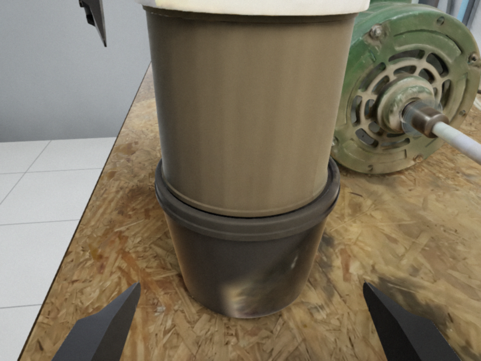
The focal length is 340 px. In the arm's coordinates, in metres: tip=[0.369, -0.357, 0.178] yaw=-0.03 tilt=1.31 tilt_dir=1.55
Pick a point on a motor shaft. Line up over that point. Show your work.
Motor shaft: at (418, 113)
Going straight down, the gripper lands at: (248, 358)
Error right in the image ≈ 0.150 m
Error up in the image ≈ 0.163 m
Image right, in the arm's axes = (cos(yaw), sin(yaw)) = (cos(-0.03), sin(-0.03)) = (1.000, -0.030)
Image up, in the arm's axes = (-sin(yaw), cos(yaw)) = (0.030, 1.000)
Move = error right × image right + error up × image up = 0.150 × (1.000, -0.030) + 0.163 × (0.030, 1.000) = (0.155, 0.159) m
New position = tip + move = (0.369, -0.357) + (0.155, 0.159) = (0.524, -0.198) m
Length of the move = √(0.155² + 0.159²) = 0.222 m
Already lined up (within 0.02 m)? 0.222 ≥ 0.02, so no
